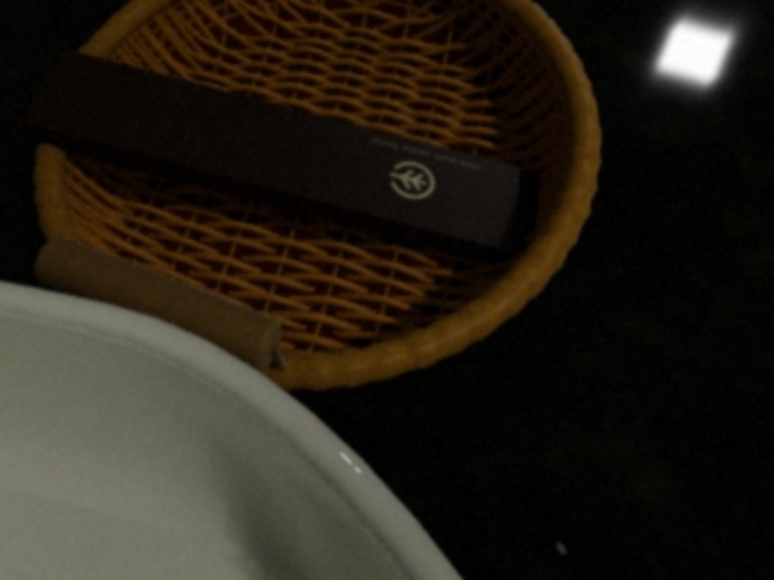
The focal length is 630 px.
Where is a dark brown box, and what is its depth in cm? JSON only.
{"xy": [208, 149], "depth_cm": 23.0}
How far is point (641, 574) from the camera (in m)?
0.187
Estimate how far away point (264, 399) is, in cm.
9.1
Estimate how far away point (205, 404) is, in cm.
10.3
